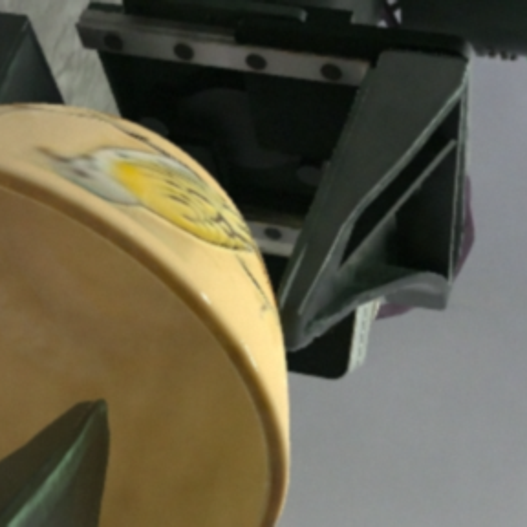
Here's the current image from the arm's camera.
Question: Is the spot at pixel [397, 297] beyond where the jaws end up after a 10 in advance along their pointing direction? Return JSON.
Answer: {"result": false}

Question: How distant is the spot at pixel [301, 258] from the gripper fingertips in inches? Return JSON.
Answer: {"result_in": 2}

